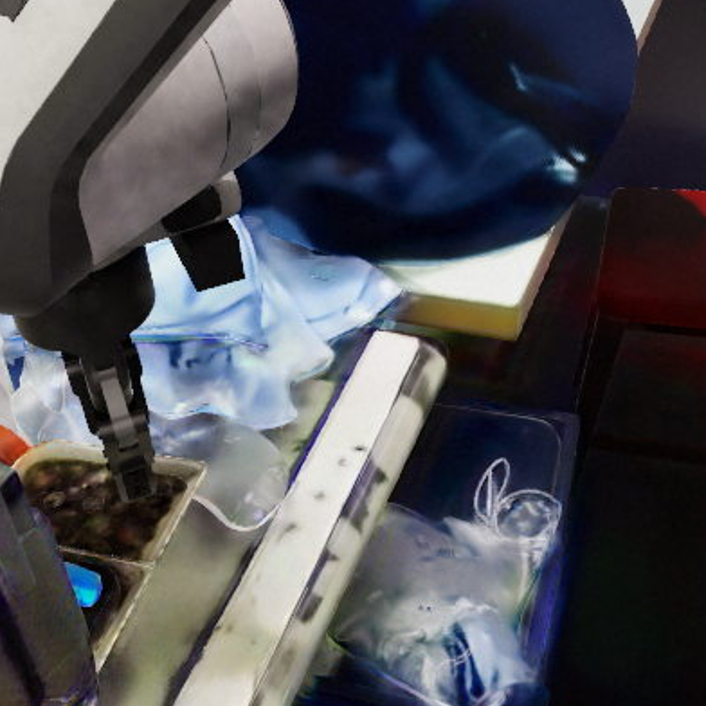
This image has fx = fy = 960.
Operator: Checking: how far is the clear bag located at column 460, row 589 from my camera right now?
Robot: 112.5 centimetres
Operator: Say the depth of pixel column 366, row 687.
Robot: 114.7 centimetres
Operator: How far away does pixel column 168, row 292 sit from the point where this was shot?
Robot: 74.7 centimetres
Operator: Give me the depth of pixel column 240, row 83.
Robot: 34.1 centimetres
